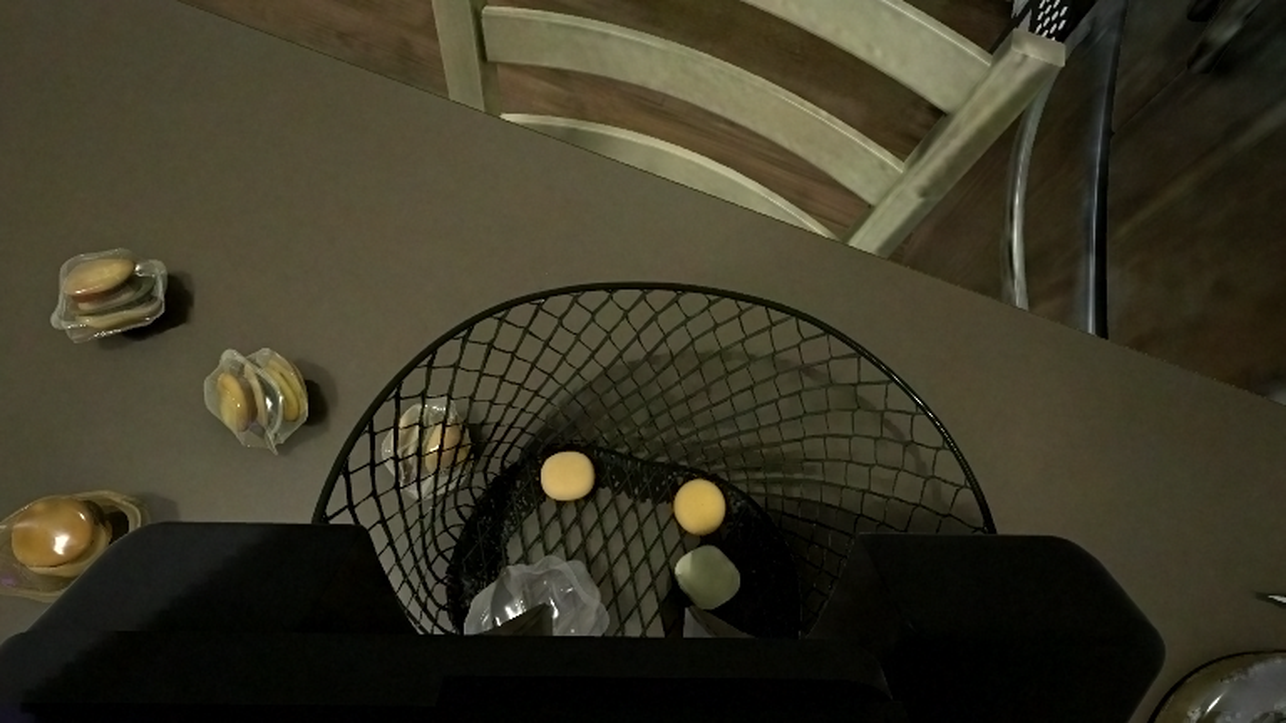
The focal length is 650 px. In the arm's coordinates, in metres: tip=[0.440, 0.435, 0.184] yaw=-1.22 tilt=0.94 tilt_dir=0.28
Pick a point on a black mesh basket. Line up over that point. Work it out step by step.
Black mesh basket: pixel (466, 551)
Spot straight below the gripper: (595, 634)
Error right in the image ≈ -0.054 m
Error up in the image ≈ 0.033 m
Image right, in the arm's axes = (cos(yaw), sin(yaw)) = (cos(-1.22), sin(-1.22)) = (0.344, -0.939)
Image up, in the arm's axes = (-sin(yaw), cos(yaw)) = (0.939, 0.344)
Move = error right × image right + error up × image up = -0.054 × (0.344, -0.939) + 0.033 × (0.939, 0.344) = (0.012, 0.062) m
New position = tip + move = (0.440, 0.435) + (0.012, 0.062) = (0.452, 0.497) m
Length of the move = √(0.012² + 0.062²) = 0.063 m
Lined up already (within 0.02 m)? 0.063 ≥ 0.02, so no
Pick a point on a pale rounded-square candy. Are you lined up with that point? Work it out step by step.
Pale rounded-square candy: pixel (707, 573)
Spot straight below the gripper: (595, 634)
Error right in the image ≈ 0.048 m
Error up in the image ≈ 0.025 m
Image right, in the arm's axes = (cos(yaw), sin(yaw)) = (cos(-1.22), sin(-1.22)) = (0.344, -0.939)
Image up, in the arm's axes = (-sin(yaw), cos(yaw)) = (0.939, 0.344)
Move = error right × image right + error up × image up = 0.048 × (0.344, -0.939) + 0.025 × (0.939, 0.344) = (0.040, -0.036) m
New position = tip + move = (0.440, 0.435) + (0.040, -0.036) = (0.480, 0.399) m
Length of the move = √(0.040² + (-0.036)²) = 0.054 m
Lined up (within 0.02 m)? 0.054 ≥ 0.02, so no
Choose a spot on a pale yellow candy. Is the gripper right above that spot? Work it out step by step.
Pale yellow candy: pixel (558, 476)
Spot straight below the gripper: (595, 634)
Error right in the image ≈ -0.018 m
Error up in the image ≈ 0.064 m
Image right, in the arm's axes = (cos(yaw), sin(yaw)) = (cos(-1.22), sin(-1.22)) = (0.344, -0.939)
Image up, in the arm's axes = (-sin(yaw), cos(yaw)) = (0.939, 0.344)
Move = error right × image right + error up × image up = -0.018 × (0.344, -0.939) + 0.064 × (0.939, 0.344) = (0.054, 0.039) m
New position = tip + move = (0.440, 0.435) + (0.054, 0.039) = (0.494, 0.474) m
Length of the move = √(0.054² + 0.039²) = 0.067 m
Lined up (within 0.02 m)? 0.067 ≥ 0.02, so no
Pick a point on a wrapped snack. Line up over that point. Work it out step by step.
Wrapped snack: pixel (255, 394)
Spot straight below the gripper: (595, 634)
Error right in the image ≈ -0.142 m
Error up in the image ≈ 0.088 m
Image right, in the arm's axes = (cos(yaw), sin(yaw)) = (cos(-1.22), sin(-1.22)) = (0.344, -0.939)
Image up, in the arm's axes = (-sin(yaw), cos(yaw)) = (0.939, 0.344)
Move = error right × image right + error up × image up = -0.142 × (0.344, -0.939) + 0.088 × (0.939, 0.344) = (0.034, 0.164) m
New position = tip + move = (0.440, 0.435) + (0.034, 0.164) = (0.474, 0.599) m
Length of the move = √(0.034² + 0.164²) = 0.167 m
Lined up already (within 0.02 m)? 0.167 ≥ 0.02, so no
